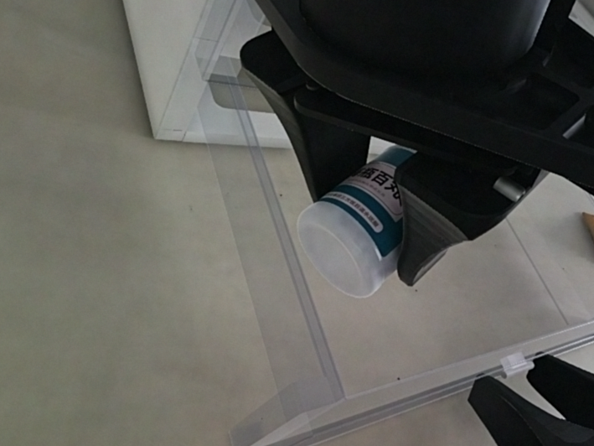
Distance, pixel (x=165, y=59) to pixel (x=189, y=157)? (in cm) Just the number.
6.1
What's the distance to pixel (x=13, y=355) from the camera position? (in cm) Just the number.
22.3
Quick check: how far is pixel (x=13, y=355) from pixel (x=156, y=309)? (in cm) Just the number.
6.1
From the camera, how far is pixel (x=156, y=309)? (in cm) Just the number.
25.9
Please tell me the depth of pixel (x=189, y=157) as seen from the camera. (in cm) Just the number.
32.2
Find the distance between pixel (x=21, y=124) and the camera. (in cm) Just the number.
28.3
